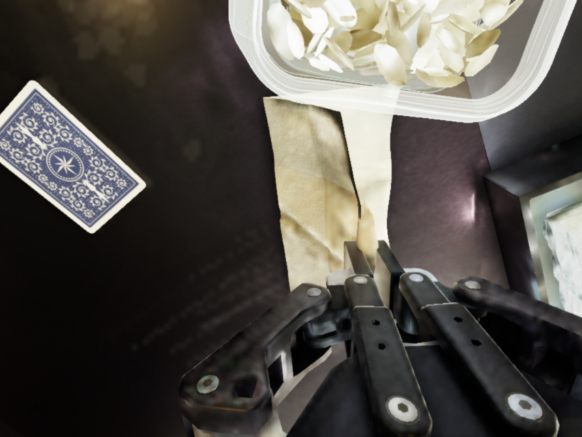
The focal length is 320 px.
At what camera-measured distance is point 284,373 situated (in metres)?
0.102

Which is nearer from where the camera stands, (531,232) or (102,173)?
(531,232)

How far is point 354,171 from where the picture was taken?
8.98 inches

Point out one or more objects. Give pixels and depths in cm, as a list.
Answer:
- single playing card (63, 141): 21.9 cm

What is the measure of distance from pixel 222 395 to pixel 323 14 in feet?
0.515

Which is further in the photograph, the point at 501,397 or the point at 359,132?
the point at 359,132

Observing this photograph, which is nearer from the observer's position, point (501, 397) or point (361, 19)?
point (501, 397)

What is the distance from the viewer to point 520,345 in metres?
0.101

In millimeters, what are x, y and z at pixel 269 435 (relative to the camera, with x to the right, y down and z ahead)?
(-5, 51, 76)

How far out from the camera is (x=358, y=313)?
0.095 m

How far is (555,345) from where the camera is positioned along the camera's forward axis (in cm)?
9.2

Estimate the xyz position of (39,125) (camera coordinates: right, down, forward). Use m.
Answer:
(-0.160, -0.060, 0.214)

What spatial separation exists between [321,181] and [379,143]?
60mm

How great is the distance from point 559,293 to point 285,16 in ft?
1.009

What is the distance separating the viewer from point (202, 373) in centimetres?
8.4

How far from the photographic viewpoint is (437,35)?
148mm

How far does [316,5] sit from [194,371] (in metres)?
0.157

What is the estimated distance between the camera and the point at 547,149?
220 mm
